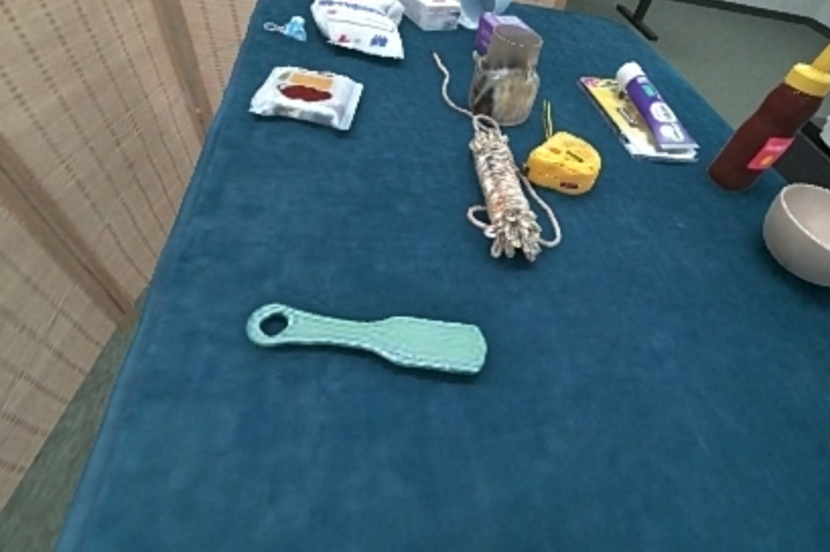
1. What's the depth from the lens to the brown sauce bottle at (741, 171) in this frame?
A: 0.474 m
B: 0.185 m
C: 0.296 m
A
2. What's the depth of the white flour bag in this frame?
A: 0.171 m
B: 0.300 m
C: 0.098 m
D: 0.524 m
D
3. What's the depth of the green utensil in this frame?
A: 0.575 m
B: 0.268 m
B
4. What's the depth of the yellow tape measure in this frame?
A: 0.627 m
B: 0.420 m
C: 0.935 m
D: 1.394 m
B
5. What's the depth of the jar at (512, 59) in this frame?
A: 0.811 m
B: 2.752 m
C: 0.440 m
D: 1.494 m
C
